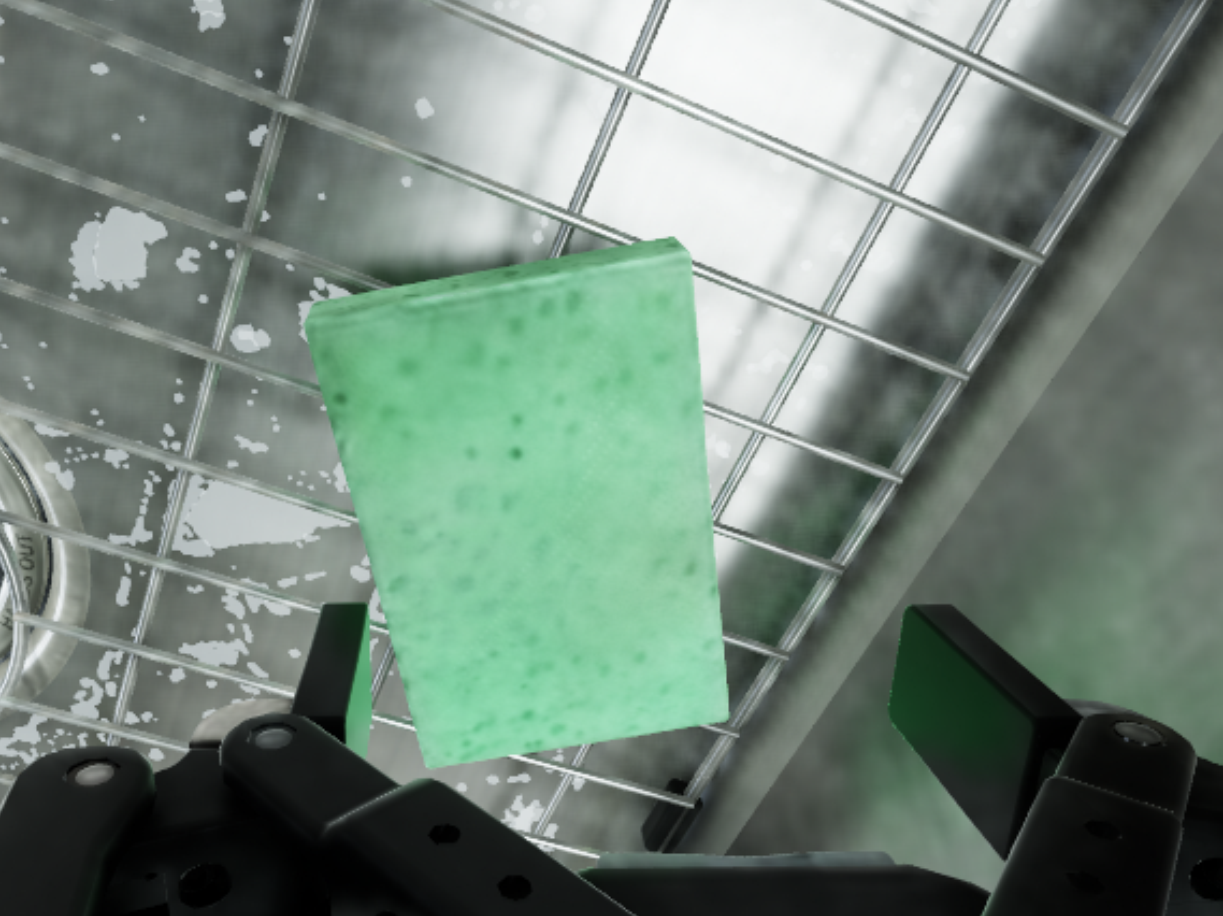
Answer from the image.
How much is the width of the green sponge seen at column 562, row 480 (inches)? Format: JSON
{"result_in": 3.0}
